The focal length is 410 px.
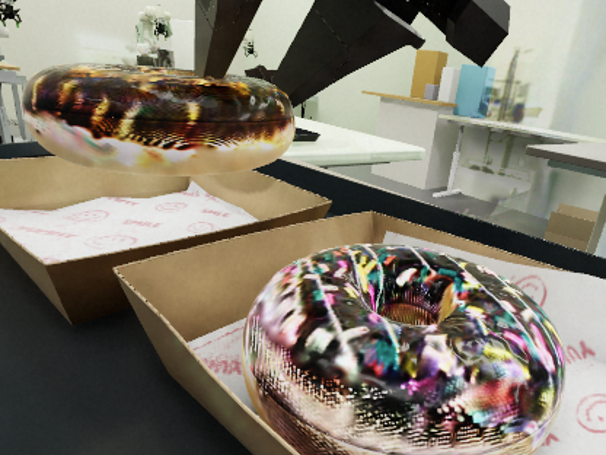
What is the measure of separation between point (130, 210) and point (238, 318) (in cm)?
14.5

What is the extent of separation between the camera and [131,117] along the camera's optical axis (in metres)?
0.135

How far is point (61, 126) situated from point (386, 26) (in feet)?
0.382

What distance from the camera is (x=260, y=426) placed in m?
0.079

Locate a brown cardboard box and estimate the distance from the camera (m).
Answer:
(222, 296), 0.156 m

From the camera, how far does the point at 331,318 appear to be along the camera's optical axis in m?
0.106

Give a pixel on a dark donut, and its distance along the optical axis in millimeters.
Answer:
[462, 411], 82 millimeters

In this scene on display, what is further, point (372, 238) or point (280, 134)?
point (372, 238)

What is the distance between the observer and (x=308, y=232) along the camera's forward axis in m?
0.190

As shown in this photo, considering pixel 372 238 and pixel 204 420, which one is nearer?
pixel 204 420

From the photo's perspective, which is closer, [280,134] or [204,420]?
[204,420]

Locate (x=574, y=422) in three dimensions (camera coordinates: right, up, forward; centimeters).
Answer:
(8.4, -6.0, 11.0)

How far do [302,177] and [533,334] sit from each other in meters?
0.257

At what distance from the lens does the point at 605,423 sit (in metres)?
0.108

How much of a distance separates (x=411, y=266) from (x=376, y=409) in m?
0.068

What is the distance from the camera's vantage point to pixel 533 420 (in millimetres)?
86

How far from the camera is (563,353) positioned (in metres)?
0.103

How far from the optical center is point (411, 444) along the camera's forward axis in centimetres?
8.1

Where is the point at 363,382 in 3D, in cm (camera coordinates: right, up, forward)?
(1.4, -3.4, 8.8)

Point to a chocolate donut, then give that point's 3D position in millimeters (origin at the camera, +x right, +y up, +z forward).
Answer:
[166, 108], at (-39, 36, 135)
